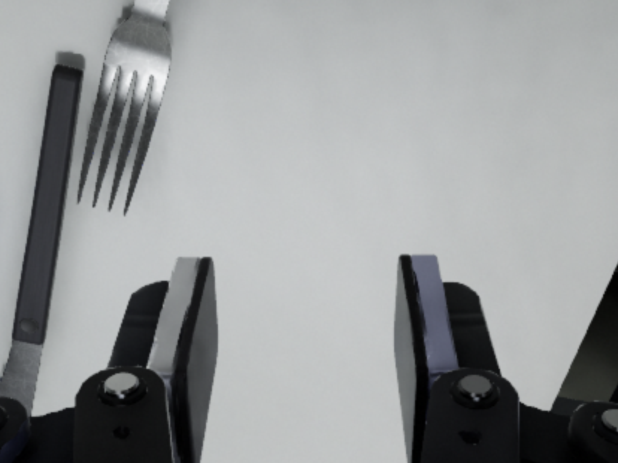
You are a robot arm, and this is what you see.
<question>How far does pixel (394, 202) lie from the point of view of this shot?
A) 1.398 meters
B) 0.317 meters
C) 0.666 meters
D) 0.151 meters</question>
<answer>B) 0.317 meters</answer>
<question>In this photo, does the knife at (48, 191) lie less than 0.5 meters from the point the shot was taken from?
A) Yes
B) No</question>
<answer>A) Yes</answer>
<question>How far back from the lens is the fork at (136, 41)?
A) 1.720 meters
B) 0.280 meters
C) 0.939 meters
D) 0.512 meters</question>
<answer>B) 0.280 meters</answer>
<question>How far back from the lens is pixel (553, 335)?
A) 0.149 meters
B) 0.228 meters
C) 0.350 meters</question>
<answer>C) 0.350 meters</answer>
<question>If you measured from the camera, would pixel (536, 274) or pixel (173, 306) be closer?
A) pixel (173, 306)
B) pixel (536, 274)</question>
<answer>A) pixel (173, 306)</answer>
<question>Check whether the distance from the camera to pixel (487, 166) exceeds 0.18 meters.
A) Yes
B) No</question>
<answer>A) Yes</answer>
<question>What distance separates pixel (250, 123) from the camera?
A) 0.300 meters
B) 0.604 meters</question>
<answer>A) 0.300 meters</answer>
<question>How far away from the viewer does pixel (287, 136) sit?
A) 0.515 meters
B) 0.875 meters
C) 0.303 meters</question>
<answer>C) 0.303 meters</answer>
